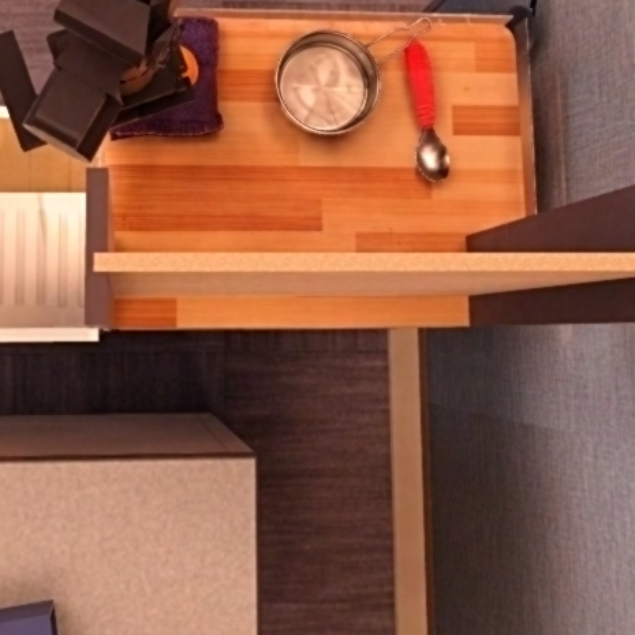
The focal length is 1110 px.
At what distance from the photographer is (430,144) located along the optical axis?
3.410 ft

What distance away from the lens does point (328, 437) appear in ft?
5.131

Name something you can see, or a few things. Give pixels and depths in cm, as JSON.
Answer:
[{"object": "spoon", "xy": [434, 154], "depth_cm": 104.0}, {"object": "silver metal pan", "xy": [320, 88], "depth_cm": 102.3}]

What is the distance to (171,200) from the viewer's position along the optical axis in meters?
0.999

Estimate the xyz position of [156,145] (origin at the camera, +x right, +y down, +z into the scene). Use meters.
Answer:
(-0.148, -0.157, 0.997)

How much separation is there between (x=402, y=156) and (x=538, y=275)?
38.4cm

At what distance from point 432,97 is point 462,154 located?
6.2 cm

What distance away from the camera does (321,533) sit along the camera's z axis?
1.560m

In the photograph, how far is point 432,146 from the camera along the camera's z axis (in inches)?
40.94

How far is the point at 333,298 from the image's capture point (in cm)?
102.4

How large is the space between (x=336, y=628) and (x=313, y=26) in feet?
2.867

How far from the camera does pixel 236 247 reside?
3.310 feet

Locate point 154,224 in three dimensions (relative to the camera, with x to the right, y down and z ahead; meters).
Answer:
(-0.148, -0.084, 0.996)

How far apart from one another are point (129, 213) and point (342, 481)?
68.5 centimetres

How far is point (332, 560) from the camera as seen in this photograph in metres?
1.562
